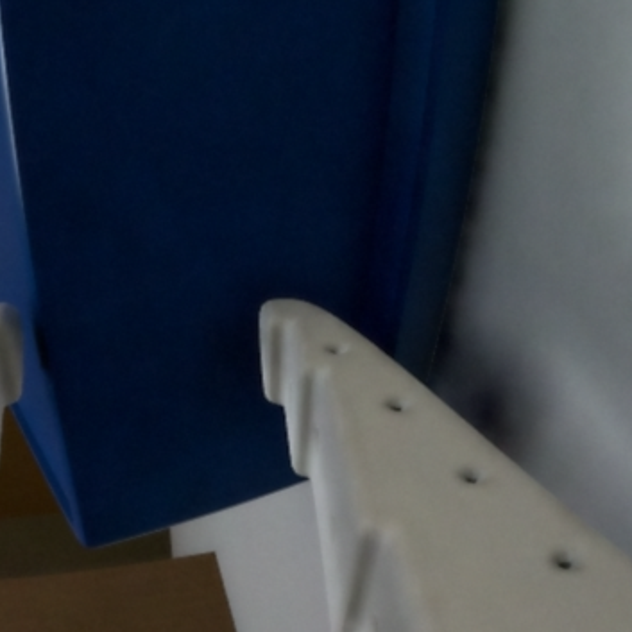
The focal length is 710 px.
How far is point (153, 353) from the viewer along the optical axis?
0.082 meters

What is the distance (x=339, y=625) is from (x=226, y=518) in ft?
0.994

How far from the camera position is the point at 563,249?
0.248 feet

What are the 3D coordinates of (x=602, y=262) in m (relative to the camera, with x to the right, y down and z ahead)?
(0.030, -0.004, 0.070)

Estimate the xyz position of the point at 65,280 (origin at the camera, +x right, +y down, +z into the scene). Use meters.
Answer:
(-0.025, -0.003, 0.069)

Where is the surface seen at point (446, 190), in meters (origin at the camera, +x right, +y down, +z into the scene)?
(0.016, -0.015, 0.086)

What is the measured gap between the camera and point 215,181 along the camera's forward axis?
0.237ft

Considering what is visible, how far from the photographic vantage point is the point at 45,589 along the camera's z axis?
1.197ft

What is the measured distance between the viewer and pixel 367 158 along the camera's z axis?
3.26 inches

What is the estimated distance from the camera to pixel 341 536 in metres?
0.051

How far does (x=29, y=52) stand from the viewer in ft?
0.175

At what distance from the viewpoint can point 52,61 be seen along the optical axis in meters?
0.055

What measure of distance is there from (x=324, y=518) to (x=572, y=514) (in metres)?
0.022

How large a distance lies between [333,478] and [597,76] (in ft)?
0.149

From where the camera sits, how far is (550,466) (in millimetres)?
83

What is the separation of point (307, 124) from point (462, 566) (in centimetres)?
5.0
